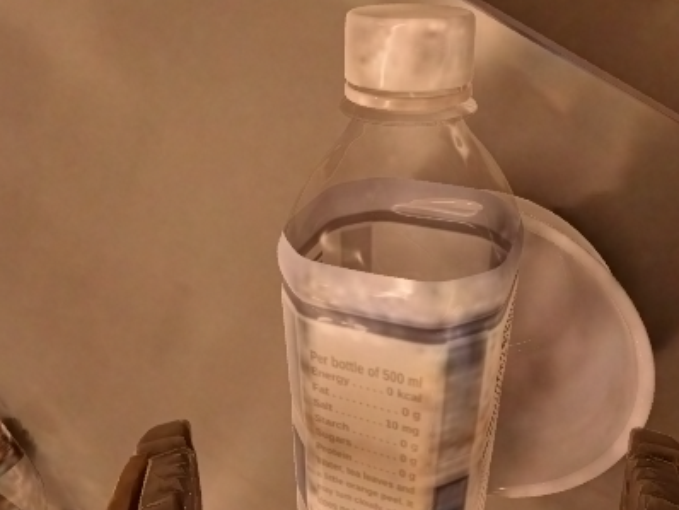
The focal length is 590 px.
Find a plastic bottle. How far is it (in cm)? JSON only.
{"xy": [430, 333], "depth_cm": 13.9}
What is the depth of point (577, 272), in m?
0.239
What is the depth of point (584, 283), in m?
0.238
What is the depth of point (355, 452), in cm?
16.5
